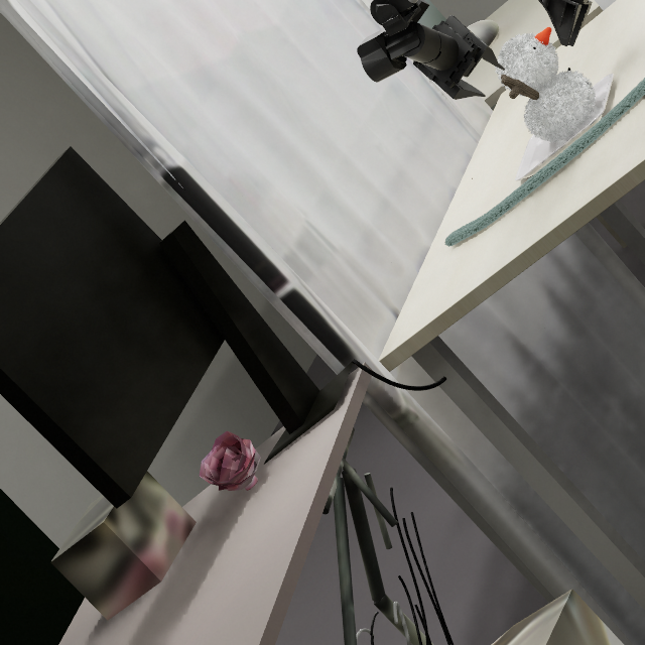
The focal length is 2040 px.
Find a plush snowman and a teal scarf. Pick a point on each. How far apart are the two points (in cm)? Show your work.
Plush snowman: at (543, 84), depth ≈ 347.1 cm
Teal scarf: at (545, 170), depth ≈ 331.7 cm
Offset in the image plane ≈ 16.0 cm
Depth offset = 347.1 − 331.7 = 15.4 cm
Distance = √(offset in the image plane² + depth offset²) = √(16.0² + 15.4²) = 22.2 cm
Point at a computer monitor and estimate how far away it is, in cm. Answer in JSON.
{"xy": [105, 381], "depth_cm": 282.4}
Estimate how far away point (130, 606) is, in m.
2.986
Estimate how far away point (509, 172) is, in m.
3.625
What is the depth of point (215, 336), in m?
3.096
